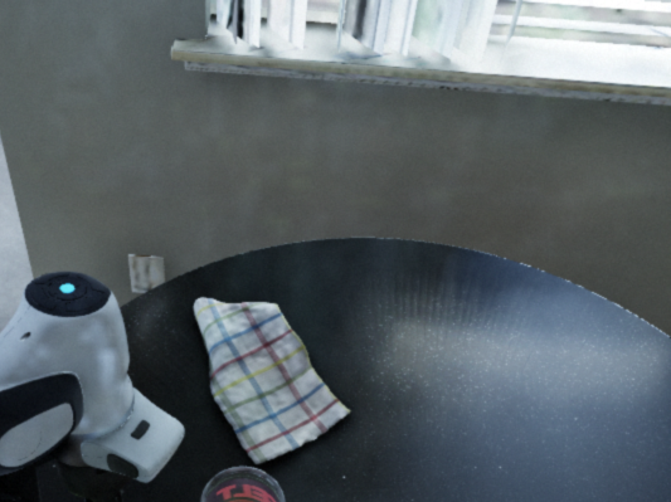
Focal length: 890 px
The width of the white checkered cloth at (x=251, y=379) is about 13.6 centimetres.
From the viewpoint of this photo, the white checkered cloth at (x=251, y=379) is 113.1 centimetres away.
